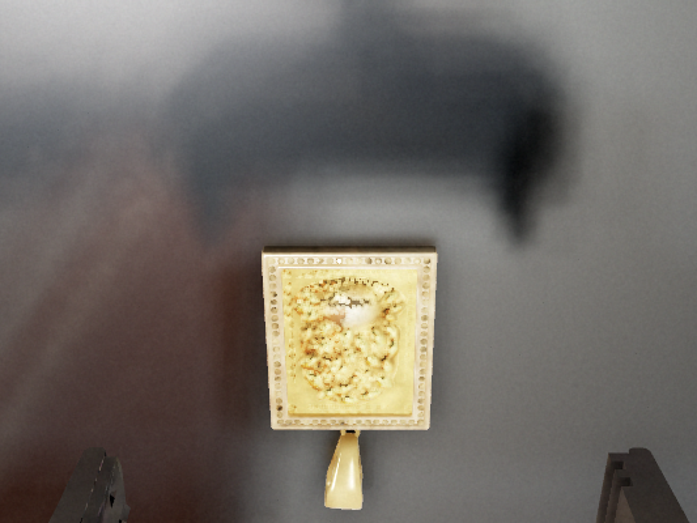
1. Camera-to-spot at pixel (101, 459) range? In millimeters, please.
147
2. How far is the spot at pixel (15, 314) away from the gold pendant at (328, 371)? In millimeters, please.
74
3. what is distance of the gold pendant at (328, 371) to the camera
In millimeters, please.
204
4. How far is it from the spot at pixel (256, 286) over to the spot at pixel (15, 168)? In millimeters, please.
57
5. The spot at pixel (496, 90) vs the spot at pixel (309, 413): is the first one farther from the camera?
no
